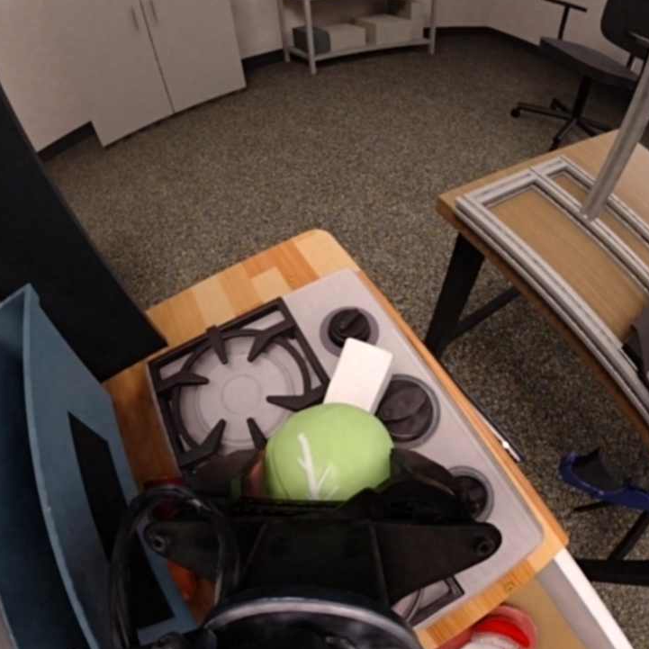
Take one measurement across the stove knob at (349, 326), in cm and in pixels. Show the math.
Physical size ≈ 3.4 cm
Edge pixels: (327, 332), (368, 322)
Size in pixels = sqrt((368 - 327)^2 + (332 - 322)^2) = 42 px
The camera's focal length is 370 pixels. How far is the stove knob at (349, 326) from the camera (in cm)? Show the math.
Distance from the camera = focal length * physical size / size in pixels = 370 * 3.4 / 42 = 30.0 cm
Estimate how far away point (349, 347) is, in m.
0.25
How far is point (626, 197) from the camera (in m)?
0.41
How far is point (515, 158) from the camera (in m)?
1.36
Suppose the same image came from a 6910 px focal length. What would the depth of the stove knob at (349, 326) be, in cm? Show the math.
Distance from the camera = focal length * physical size / size in pixels = 6910 * 3.4 / 42 = 559.4 cm
